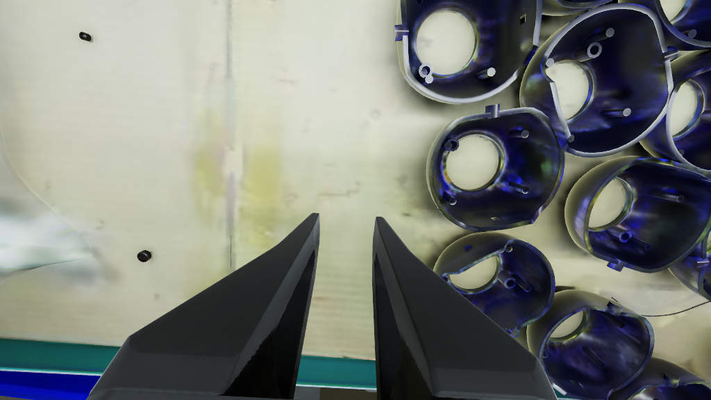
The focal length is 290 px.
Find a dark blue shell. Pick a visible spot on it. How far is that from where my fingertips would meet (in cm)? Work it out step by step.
Where the fingertips would meet: pixel (347, 226), depth ~ 12.0 cm
Dark blue shell: pixel (526, 133), depth ~ 15.0 cm
Ahead = object depth - fingertip depth = 15.0 - 12.0 = 3.0 cm
Right of the fingertips ~ 9.2 cm
Down from the fingertips ~ -4.5 cm
Total distance = sqrt(ahead**2 + right**2 + down**2) = sqrt(3.0**2 + 9.2**2 + (-4.5)**2) = 10.7 cm
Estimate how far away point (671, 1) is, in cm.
15.4
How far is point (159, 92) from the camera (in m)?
0.165
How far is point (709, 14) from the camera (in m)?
0.147
